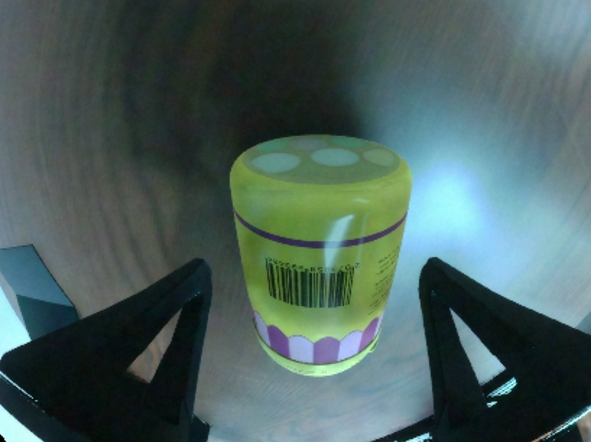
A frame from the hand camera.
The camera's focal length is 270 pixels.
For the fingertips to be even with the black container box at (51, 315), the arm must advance 21 mm.
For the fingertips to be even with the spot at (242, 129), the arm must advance 37 mm.
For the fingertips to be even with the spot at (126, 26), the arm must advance 40 mm.
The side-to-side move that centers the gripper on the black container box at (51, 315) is 309 mm left.
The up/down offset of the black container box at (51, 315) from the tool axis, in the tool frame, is 150 mm down.
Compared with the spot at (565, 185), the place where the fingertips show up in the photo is lower.
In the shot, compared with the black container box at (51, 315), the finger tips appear higher.
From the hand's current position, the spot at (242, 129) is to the left.
